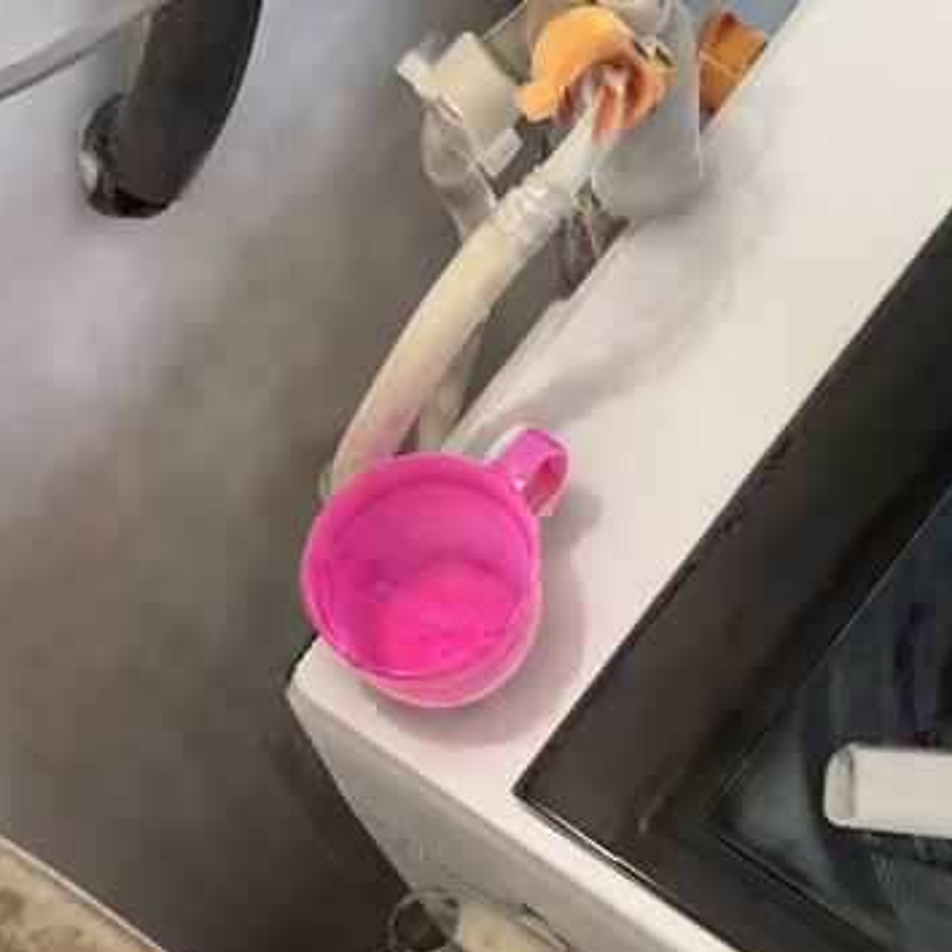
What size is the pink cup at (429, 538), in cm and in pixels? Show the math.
Actual span ≈ 8.4 cm
Endpoints: (397, 698), (447, 452)
Span in pixels = √((447 - 397)² + (698 - 452)²) = 251 px
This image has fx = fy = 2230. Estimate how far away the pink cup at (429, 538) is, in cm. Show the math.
Depth = focal length · actual span / span in pixels = 2230 · 8.4 / 251 = 74.6 cm
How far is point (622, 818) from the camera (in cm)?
74.7
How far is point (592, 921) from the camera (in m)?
0.756
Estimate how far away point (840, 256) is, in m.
0.787
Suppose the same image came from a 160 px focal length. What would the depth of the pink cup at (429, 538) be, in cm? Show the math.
Depth = focal length · actual span / span in pixels = 160 · 8.4 / 251 = 5.4 cm
